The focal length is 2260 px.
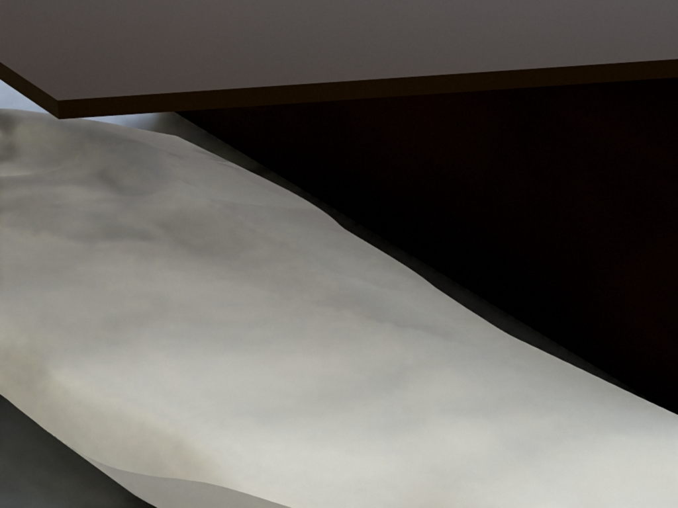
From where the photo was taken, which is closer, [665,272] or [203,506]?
[203,506]

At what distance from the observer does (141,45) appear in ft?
1.51

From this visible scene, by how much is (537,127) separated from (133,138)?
113 mm

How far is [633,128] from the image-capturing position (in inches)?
20.63

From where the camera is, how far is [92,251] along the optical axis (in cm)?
54.2

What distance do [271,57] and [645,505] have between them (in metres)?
0.12

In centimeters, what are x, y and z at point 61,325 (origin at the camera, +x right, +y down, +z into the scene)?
(-6.3, 1.6, 50.9)

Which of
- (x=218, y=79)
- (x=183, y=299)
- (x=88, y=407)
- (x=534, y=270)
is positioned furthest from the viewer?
(x=534, y=270)

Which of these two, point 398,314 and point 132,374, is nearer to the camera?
point 132,374

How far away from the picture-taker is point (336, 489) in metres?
0.47

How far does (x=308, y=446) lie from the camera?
0.48 metres

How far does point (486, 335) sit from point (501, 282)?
0.06m

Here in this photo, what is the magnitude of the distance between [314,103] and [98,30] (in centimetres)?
17.1

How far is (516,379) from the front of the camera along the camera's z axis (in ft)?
1.67

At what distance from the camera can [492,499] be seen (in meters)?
0.47

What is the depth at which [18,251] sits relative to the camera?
0.54 m

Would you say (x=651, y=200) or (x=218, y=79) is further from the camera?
(x=651, y=200)

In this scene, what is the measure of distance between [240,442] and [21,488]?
6.4cm

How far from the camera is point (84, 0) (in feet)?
1.58

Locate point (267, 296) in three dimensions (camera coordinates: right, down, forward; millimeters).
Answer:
(-17, 10, 532)

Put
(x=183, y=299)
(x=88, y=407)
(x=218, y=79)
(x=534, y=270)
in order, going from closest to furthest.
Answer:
(x=218, y=79) < (x=88, y=407) < (x=183, y=299) < (x=534, y=270)

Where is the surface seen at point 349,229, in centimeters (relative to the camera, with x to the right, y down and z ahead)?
(0.3, -0.7, 62.9)

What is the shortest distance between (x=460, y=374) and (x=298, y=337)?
0.126 ft
